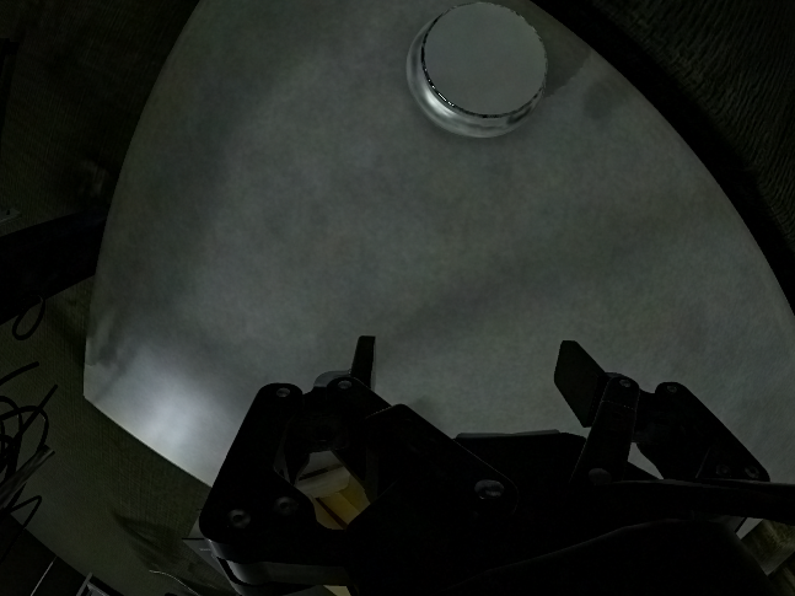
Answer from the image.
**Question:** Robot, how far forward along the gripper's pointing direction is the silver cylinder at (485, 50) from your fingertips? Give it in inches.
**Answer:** 1.2 in

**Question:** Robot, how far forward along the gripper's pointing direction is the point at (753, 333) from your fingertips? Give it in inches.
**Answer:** 3.5 in

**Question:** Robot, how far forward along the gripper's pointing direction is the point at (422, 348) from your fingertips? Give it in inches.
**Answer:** 4.0 in

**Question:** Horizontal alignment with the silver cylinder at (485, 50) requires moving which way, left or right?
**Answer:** right

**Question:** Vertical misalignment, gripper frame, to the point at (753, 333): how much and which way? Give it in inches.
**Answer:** 1.8 in down

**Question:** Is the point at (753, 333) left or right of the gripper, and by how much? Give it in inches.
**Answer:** 13.0 in to the right

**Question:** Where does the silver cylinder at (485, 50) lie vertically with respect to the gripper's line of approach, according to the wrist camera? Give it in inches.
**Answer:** 5.5 in up

